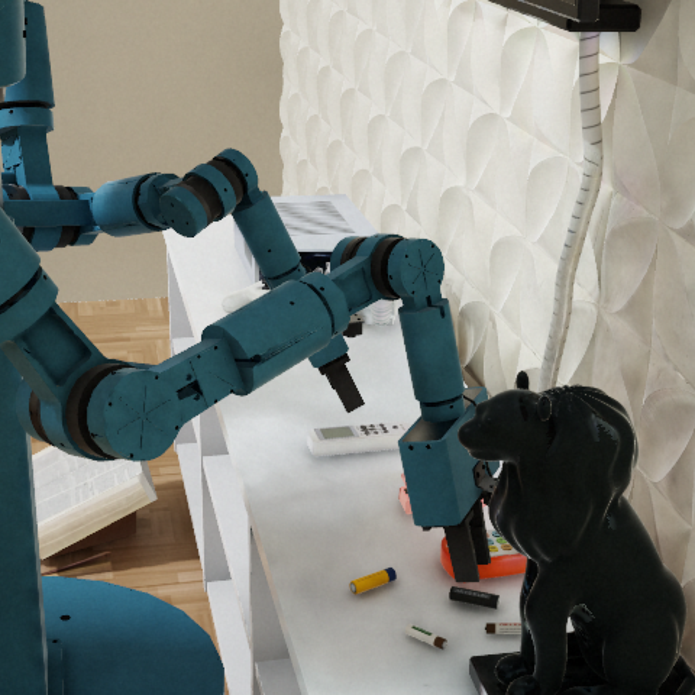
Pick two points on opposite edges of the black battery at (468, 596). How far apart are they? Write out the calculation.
Physical span ≈ 5.1 cm
Endpoints: (448, 592), (499, 602)
Span in pixels = √((499 − 448)² + (602 − 592)²) = 52 px
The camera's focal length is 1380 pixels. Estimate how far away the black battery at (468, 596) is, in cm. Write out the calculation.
Distance = focal length × physical span ÷ span in pixels = 1380 × 5.1 ÷ 52 = 135.3 cm
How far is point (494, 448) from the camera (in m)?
1.080
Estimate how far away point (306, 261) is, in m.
2.212
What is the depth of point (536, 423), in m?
1.073
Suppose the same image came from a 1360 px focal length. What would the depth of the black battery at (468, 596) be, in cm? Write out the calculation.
Distance = focal length × physical span ÷ span in pixels = 1360 × 5.1 ÷ 52 = 133.4 cm
